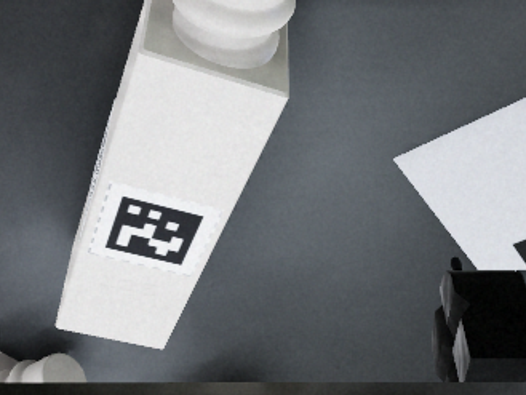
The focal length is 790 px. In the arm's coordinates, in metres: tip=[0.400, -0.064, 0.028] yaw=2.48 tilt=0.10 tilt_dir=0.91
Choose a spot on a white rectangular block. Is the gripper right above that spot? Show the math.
White rectangular block: pixel (167, 219)
Where the gripper would land: (230, 38)
Gap right in the image ≈ -0.017 m
Gap up in the image ≈ -0.046 m
Image right, in the arm's axes = (cos(yaw), sin(yaw)) = (cos(2.48), sin(2.48)) = (-0.789, 0.614)
Image up, in the arm's axes = (-sin(yaw), cos(yaw)) = (-0.614, -0.789)
Move = gap right × image right + gap up × image up = -0.017 × (-0.789, 0.614) + (-0.046) × (-0.614, -0.789) = (0.042, 0.026) m
Goal = tip + move = (0.400, -0.064) + (0.042, 0.026) = (0.442, -0.038) m
Distance to move = √(0.042² + 0.026²) = 0.049 m
Lined up (within 0.02 m)? 0.049 ≥ 0.02, so no
